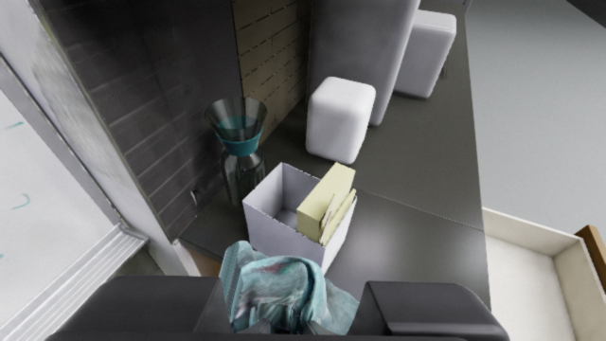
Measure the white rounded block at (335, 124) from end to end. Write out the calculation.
Physical size ≈ 21.6 cm
Edges: (326, 158), (347, 79)
Apparent size = sqrt((347 - 326)^2 + (158 - 79)^2) = 82 px
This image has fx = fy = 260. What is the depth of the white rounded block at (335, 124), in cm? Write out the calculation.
Depth = focal length * physical size / apparent size = 260 * 21.6 / 82 = 68.5 cm
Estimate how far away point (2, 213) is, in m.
0.38
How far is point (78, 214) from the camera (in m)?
0.48
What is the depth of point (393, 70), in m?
0.73
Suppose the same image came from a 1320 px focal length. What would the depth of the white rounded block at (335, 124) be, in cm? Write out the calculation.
Depth = focal length * physical size / apparent size = 1320 * 21.6 / 82 = 347.7 cm
